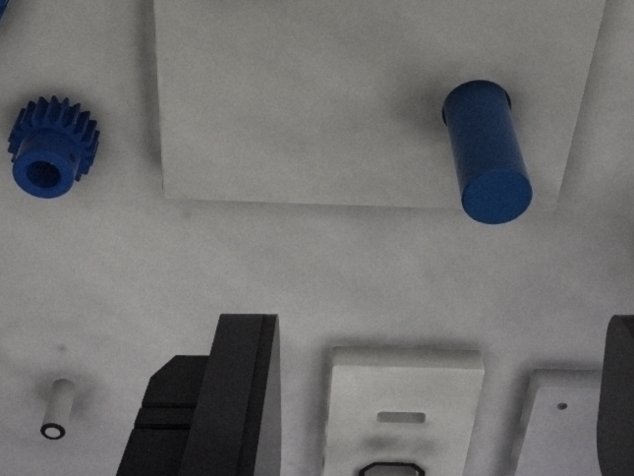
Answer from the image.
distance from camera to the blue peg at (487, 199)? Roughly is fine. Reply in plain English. Looking through the camera, the blue peg at (487, 199) is about 23 cm away.
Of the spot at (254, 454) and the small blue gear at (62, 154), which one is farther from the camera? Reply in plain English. Seen from the camera, of the small blue gear at (62, 154) and the spot at (254, 454) the further one is the small blue gear at (62, 154).
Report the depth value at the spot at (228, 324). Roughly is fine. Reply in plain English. Seen from the camera, the spot at (228, 324) lies at a depth of 12 cm.
